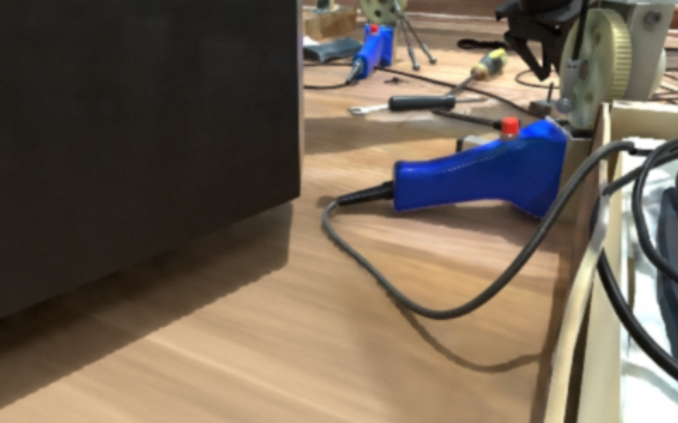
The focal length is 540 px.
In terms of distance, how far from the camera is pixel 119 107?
0.747 ft

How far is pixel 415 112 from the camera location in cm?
65.3

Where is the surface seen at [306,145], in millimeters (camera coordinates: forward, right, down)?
(540, -32, -65)

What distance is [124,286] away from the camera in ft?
1.039

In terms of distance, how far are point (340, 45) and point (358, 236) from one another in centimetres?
66.8

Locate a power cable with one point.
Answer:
[541, 229]

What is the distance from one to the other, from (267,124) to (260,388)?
134 millimetres

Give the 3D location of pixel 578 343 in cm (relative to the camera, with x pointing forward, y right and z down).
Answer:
(27.3, 11.9, 6.5)

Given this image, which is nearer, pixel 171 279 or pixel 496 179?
pixel 171 279

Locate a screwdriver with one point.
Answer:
(492, 66)

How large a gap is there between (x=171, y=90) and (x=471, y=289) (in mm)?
198

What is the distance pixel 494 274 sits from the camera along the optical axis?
0.335m

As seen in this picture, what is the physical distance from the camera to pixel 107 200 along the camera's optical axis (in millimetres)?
238

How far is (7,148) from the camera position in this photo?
20.1cm

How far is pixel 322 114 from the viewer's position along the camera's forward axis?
637 millimetres

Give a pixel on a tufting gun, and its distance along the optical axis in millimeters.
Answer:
[630, 61], 329 millimeters

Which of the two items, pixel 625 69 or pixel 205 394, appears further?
pixel 625 69

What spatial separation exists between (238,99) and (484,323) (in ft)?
0.570

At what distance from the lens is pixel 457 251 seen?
0.359 metres

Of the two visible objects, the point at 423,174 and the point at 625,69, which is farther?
the point at 423,174
